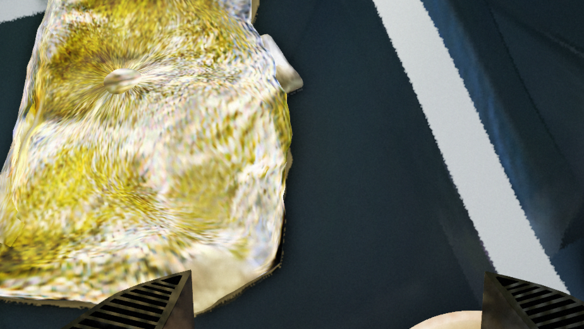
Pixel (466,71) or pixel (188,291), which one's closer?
pixel (188,291)
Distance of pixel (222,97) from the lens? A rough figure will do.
about 15 inches
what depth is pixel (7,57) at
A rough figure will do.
about 17 inches
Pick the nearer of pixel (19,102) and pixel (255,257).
pixel (255,257)
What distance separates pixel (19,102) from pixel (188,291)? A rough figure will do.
about 12 inches
